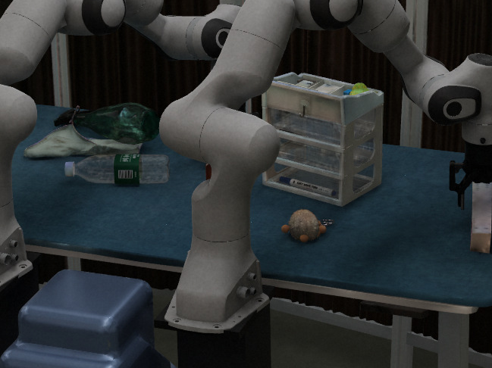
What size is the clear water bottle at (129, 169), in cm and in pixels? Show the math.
True size ≈ 21.5 cm
Opposite edges: (72, 169), (169, 169)
Size in the image = 169 − 72 = 97 px
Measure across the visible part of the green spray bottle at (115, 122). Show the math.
True size ≈ 8.3 cm
Opposite edges: (114, 139), (118, 103)
Size in the image = √((118 − 114)² + (139 − 103)²) = 36 px
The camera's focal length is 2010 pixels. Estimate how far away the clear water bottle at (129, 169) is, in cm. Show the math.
Distance = focal length × true size ÷ size in the image = 2010 × 21.5 ÷ 97 = 445.5 cm
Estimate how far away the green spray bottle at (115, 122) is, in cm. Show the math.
Distance = focal length × true size ÷ size in the image = 2010 × 8.3 ÷ 36 = 463.4 cm
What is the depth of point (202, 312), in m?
3.753
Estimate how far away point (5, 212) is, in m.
3.960
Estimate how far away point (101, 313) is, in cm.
377.4
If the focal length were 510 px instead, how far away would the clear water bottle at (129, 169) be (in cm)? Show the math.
Distance = focal length × true size ÷ size in the image = 510 × 21.5 ÷ 97 = 113.0 cm
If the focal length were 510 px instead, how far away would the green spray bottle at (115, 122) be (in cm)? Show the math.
Distance = focal length × true size ÷ size in the image = 510 × 8.3 ÷ 36 = 117.6 cm
